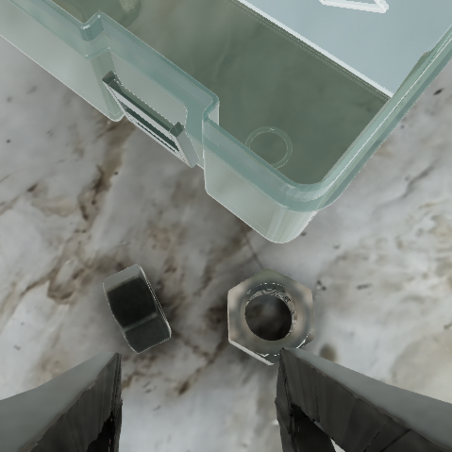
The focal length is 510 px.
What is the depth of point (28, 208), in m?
0.169
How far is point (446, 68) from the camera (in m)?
0.171
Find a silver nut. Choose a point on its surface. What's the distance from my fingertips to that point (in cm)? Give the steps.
Where the fingertips would meet: at (196, 376), depth ≈ 11.0 cm
Silver nut: at (302, 321), depth ≈ 13.8 cm
Forward = object depth - fingertip depth = 13.8 - 11.0 = 2.8 cm
Right of the fingertips ≈ 3.0 cm
Down from the fingertips ≈ -0.7 cm
Distance = √(forward² + right² + down²) = √(2.8² + 3.0² + (-0.7)²) = 4.2 cm
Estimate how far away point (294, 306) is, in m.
0.141
